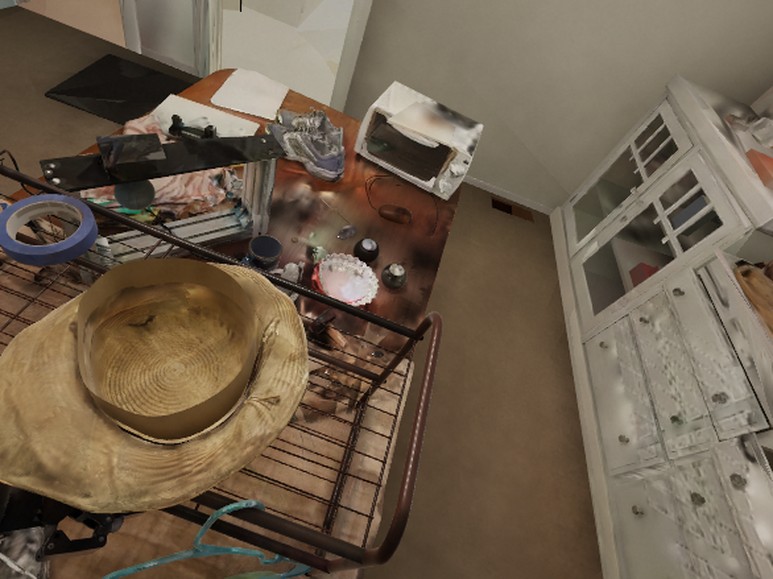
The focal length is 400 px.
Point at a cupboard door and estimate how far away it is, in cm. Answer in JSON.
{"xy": [687, 252], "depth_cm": 167.7}
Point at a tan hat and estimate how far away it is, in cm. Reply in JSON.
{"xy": [136, 406], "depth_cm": 45.3}
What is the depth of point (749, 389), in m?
1.25
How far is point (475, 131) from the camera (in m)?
1.32
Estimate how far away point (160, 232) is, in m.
0.60
